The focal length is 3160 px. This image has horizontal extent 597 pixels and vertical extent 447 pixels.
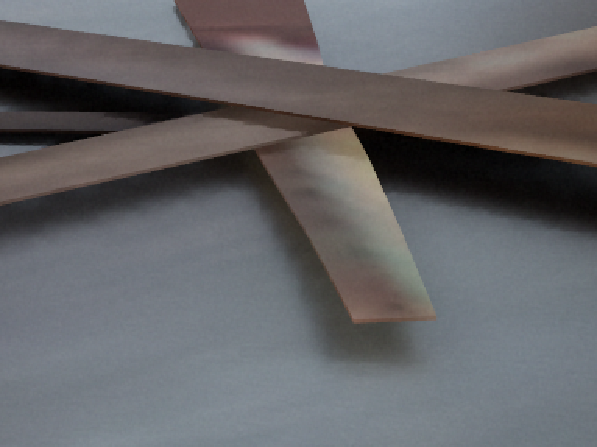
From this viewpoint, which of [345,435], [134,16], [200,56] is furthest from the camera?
[134,16]

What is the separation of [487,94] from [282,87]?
0.04 meters

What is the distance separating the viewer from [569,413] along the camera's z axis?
0.43 meters

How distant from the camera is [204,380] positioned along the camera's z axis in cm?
44.6

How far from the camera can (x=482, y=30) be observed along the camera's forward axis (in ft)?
2.20

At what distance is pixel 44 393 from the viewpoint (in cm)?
44.3

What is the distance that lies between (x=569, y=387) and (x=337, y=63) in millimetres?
214

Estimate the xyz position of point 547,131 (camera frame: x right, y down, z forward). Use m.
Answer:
(0.043, -0.016, 0.541)

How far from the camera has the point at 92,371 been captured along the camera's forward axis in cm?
45.1

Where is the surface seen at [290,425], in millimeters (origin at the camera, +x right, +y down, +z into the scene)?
(-1, 27, 426)

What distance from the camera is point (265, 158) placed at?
0.55 meters

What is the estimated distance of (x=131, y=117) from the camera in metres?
0.59

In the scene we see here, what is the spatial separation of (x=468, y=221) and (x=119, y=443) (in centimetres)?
11.8

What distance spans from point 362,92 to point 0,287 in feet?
0.35

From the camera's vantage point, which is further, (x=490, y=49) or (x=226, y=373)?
(x=490, y=49)

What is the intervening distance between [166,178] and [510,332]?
11.1cm

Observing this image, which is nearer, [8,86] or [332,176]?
[332,176]

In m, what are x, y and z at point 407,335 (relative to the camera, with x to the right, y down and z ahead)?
(0.016, 0.016, 0.463)

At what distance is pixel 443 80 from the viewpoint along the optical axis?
23.70 inches

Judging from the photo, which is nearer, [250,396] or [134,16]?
[250,396]

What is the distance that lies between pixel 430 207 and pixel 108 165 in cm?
5.6

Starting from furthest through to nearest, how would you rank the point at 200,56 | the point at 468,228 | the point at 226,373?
the point at 200,56 > the point at 468,228 > the point at 226,373

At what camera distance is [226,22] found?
2.226 feet
